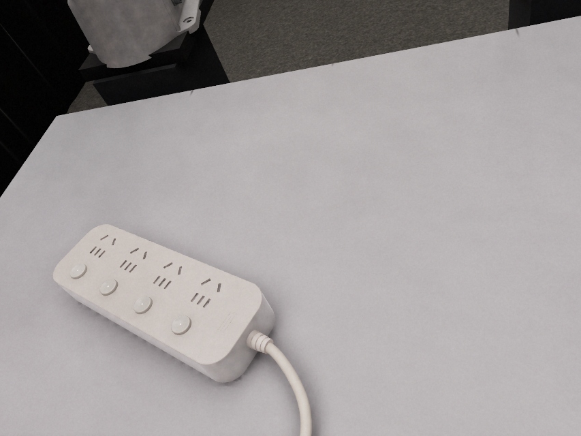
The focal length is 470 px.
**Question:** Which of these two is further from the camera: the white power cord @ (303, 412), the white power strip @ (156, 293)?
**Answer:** The white power strip.

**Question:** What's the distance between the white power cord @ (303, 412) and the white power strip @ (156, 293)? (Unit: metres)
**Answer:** Around 0.148 meters.

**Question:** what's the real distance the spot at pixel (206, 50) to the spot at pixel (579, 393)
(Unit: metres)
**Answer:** Around 0.694 meters.

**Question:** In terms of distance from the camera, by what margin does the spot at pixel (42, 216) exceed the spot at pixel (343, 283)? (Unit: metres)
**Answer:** Around 0.171 meters.

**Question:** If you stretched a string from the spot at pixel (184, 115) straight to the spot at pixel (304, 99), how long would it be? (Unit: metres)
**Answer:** Around 0.153 meters.

